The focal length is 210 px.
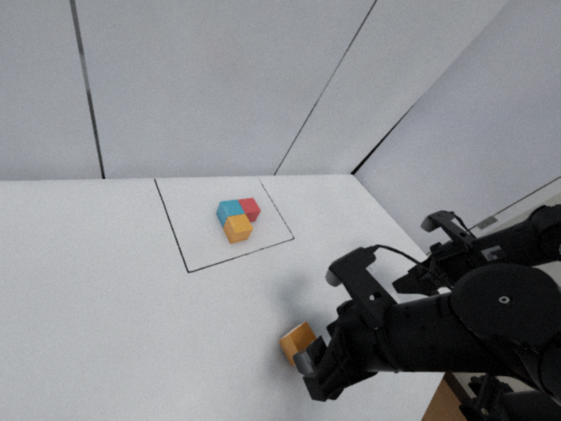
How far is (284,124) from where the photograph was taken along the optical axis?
48.9 cm

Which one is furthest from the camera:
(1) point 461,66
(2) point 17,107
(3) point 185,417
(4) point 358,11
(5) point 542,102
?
(1) point 461,66

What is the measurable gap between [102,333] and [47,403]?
65mm

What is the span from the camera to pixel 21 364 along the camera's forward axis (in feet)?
0.716

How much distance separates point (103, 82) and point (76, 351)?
13.35 inches

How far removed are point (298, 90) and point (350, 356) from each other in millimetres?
457

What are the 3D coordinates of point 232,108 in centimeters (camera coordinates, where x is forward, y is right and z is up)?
(39.7, -9.1, 19.4)

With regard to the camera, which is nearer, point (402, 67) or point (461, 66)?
point (402, 67)

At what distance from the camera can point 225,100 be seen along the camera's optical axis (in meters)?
0.378

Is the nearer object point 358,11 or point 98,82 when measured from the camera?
point 98,82

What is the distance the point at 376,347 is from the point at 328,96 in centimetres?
48.5

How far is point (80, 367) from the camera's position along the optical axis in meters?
0.233

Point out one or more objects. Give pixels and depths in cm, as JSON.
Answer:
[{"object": "blue block", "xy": [228, 208], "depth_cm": 42.3}]

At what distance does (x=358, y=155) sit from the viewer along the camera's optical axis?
78.7 centimetres

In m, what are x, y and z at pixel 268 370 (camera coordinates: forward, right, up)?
(0.306, -0.017, -0.235)

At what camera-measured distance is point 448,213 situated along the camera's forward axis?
400 millimetres

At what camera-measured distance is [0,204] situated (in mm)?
300

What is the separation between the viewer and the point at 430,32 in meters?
0.467
